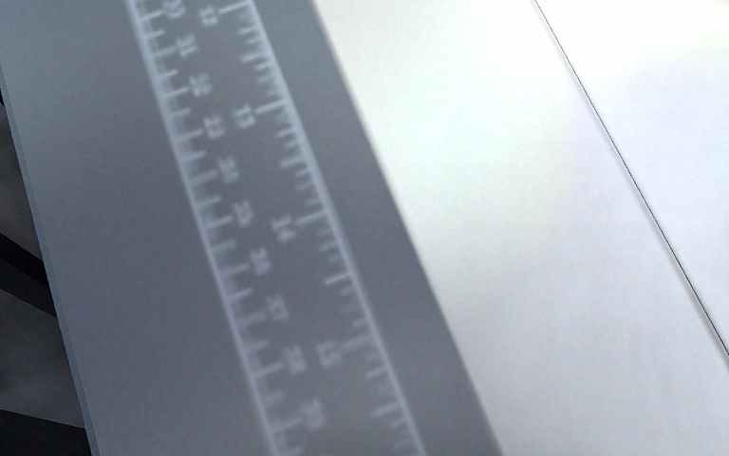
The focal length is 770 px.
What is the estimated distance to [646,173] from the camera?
0.147 metres

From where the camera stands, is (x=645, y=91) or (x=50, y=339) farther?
(x=50, y=339)

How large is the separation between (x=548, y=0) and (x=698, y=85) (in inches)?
1.36

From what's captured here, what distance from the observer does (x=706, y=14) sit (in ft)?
0.518

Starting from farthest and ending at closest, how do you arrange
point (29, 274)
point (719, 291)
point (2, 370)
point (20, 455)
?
1. point (2, 370)
2. point (29, 274)
3. point (20, 455)
4. point (719, 291)

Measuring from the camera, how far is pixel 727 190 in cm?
14.5

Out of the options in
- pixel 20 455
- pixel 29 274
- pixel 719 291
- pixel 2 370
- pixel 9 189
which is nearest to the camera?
pixel 719 291

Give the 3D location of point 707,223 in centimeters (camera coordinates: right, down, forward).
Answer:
(6.4, -0.1, 14.3)

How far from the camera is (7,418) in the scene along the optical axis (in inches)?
19.55

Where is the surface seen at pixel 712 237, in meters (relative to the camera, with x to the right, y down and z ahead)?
(0.064, 0.002, 0.143)

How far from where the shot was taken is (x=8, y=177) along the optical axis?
935 mm

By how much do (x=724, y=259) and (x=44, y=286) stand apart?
0.604 metres

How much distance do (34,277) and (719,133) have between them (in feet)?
1.920

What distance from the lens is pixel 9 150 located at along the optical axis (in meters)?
0.947

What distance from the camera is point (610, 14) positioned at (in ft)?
0.521

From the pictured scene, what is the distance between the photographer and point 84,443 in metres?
0.615

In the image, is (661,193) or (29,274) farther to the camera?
(29,274)

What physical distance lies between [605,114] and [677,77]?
0.017m

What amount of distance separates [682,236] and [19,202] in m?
0.912

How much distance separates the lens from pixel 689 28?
0.516 feet

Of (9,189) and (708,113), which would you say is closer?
(708,113)

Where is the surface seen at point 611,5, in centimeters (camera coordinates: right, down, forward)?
(5.1, -4.6, 16.0)
